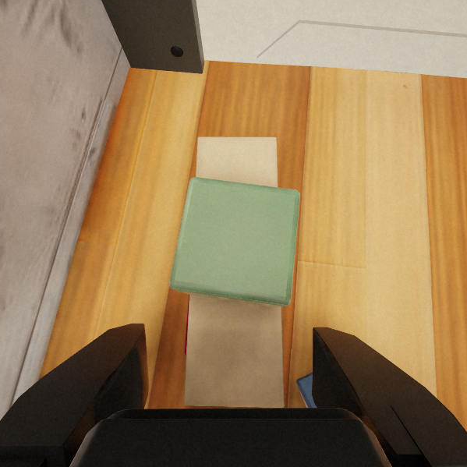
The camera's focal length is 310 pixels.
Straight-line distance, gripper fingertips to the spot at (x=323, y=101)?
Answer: 139 mm
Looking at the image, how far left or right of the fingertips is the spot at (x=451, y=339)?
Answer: 96 mm right
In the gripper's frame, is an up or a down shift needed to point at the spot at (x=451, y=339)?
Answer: down
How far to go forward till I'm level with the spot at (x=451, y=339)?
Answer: 34 mm
